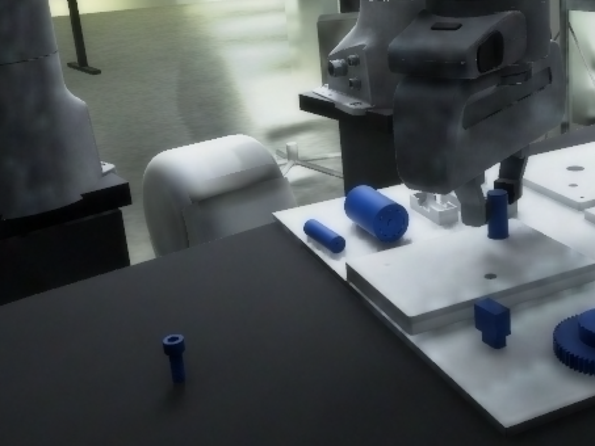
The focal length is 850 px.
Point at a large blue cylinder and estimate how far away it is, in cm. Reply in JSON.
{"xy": [359, 202], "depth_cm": 70.7}
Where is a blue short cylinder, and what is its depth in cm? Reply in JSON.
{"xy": [502, 219], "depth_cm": 64.3}
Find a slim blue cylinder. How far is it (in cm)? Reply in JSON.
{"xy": [338, 243], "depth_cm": 67.4}
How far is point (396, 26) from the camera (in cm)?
104.8
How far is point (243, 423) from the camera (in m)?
0.473
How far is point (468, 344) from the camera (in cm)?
52.6
